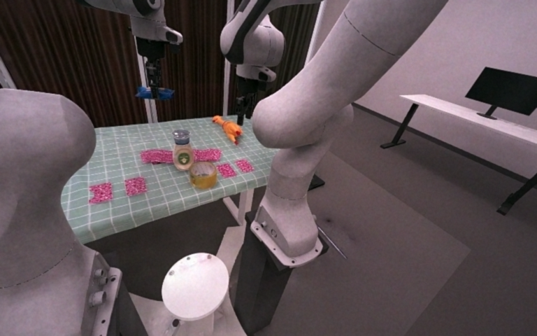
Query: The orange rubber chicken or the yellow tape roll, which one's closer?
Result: The yellow tape roll
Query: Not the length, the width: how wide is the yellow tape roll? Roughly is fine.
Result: 9 cm
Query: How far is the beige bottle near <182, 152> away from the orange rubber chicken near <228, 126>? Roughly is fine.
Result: 35 cm
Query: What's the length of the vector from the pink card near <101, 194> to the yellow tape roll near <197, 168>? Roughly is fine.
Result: 30 cm
